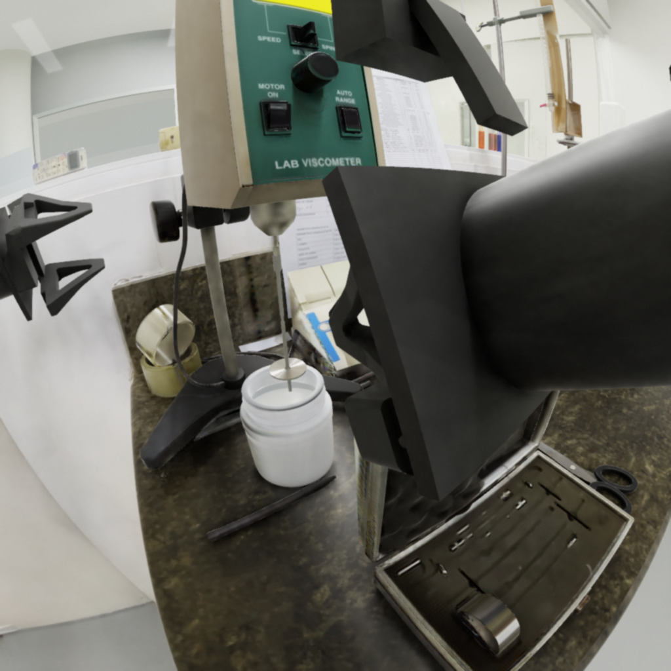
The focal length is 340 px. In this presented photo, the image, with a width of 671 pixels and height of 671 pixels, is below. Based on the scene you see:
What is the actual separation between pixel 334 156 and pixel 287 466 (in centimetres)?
26.3

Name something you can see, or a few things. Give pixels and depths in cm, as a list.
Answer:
- short silver cylinder (500, 622): 14.6 cm
- white remote control (78, 162): 38.0 cm
- white sample jar (274, 441): 28.8 cm
- black pen (316, 486): 31.8 cm

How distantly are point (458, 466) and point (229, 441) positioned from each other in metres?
0.37

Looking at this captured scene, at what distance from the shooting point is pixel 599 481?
0.897 feet

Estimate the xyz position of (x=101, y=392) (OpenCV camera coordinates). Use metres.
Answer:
(-0.415, 0.102, 0.509)

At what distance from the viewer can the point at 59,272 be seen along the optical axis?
11.48 inches

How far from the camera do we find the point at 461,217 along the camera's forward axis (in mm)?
72

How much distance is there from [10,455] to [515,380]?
85.7 cm

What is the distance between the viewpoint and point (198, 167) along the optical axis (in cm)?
19.9

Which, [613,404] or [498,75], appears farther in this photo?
[613,404]

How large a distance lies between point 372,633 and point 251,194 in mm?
308

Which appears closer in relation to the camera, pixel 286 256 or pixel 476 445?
pixel 476 445

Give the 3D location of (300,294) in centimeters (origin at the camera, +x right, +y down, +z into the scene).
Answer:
(-5.4, -6.3, 52.7)

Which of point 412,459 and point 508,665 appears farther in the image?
point 508,665

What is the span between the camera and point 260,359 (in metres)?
0.48

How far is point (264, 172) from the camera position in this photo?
0.16 meters

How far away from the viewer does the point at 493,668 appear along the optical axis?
0.424ft

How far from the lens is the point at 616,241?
40 mm
